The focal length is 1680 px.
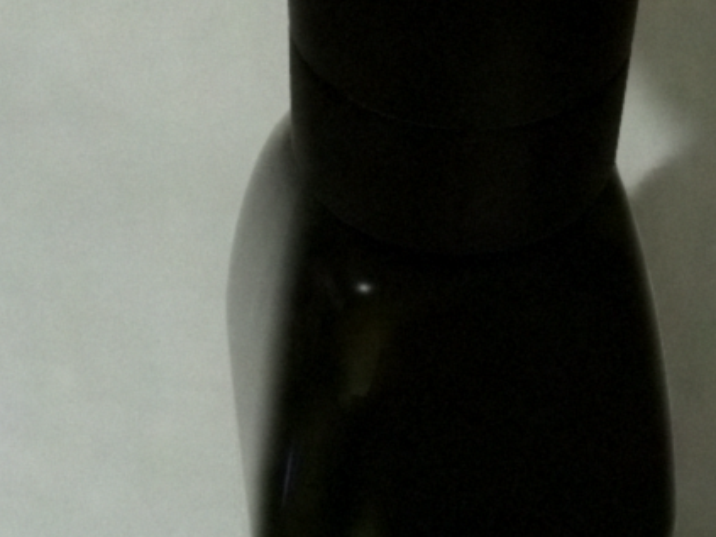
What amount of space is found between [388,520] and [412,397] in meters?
0.017

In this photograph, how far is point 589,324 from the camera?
18.3cm

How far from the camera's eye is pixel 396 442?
18.6 cm

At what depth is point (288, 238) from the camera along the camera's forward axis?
188 mm

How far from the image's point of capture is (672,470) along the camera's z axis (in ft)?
0.658

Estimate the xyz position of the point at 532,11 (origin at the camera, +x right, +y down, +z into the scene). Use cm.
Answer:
(1.6, -2.4, 15.5)

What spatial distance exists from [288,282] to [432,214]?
2.2 centimetres

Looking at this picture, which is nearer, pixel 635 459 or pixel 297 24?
pixel 297 24

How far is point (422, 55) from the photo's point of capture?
15.9cm

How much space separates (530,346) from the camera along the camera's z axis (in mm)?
183

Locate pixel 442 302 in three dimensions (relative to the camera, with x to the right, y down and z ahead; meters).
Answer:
(0.009, 0.004, 0.179)

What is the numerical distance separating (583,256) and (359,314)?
0.99 inches

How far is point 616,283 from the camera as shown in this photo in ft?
0.605

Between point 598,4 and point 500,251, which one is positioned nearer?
point 598,4

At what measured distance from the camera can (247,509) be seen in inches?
8.17

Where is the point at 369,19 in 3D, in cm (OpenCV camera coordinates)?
(0.1, -2.4, 15.8)

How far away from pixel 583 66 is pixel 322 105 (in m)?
0.027

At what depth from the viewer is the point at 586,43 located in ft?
0.529

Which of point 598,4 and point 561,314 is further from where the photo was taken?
point 561,314

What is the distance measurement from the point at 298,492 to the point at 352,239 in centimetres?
3.0
